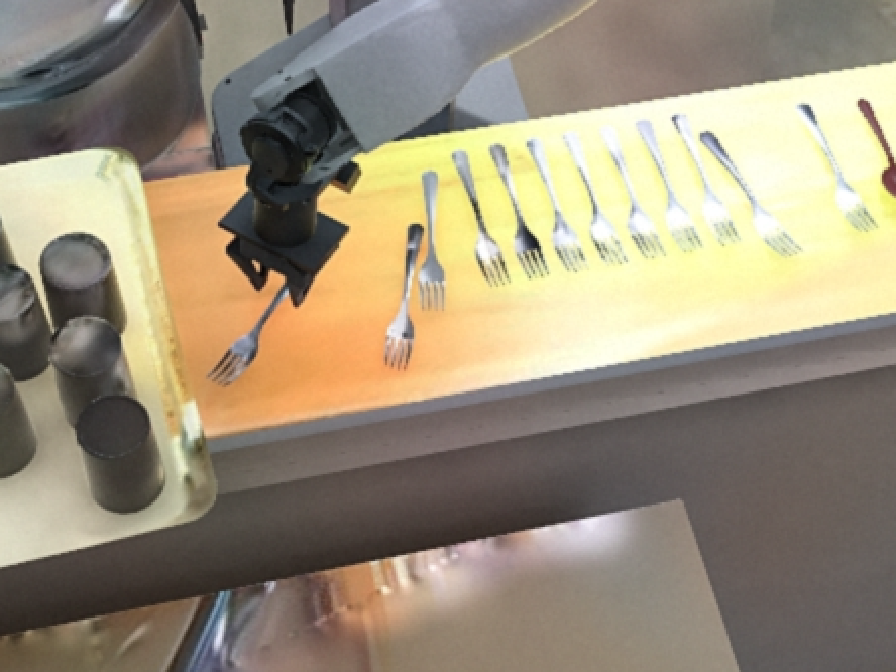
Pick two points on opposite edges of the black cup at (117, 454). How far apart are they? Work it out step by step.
Actual span: about 6.6 cm
Opposite edges: (82, 463), (157, 444)
Span in pixels = sqrt((157 - 82)^2 + (463 - 444)^2) = 77 px
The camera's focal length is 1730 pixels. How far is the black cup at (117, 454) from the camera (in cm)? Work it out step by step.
Depth = focal length * actual span / span in pixels = 1730 * 6.6 / 77 = 148.3 cm
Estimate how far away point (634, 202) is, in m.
1.77
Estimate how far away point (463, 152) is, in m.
1.80
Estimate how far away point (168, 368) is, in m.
1.64
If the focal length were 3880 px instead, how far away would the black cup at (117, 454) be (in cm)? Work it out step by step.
Depth = focal length * actual span / span in pixels = 3880 * 6.6 / 77 = 332.6 cm
